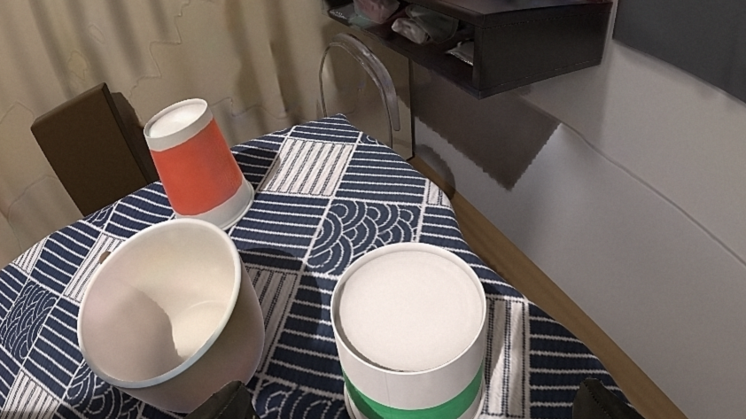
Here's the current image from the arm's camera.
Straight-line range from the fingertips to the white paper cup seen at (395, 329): 38 millimeters.
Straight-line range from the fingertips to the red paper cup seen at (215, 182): 238 millimeters.
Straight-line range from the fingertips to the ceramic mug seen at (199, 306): 197 millimeters.
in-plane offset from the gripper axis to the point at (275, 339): Left: 84 millimeters; down: 79 millimeters.
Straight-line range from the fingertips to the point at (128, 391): 139 millimeters.
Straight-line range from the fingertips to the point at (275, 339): 154 millimeters.
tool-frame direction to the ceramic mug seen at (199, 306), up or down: Down.
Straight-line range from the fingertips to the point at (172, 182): 247 millimeters.
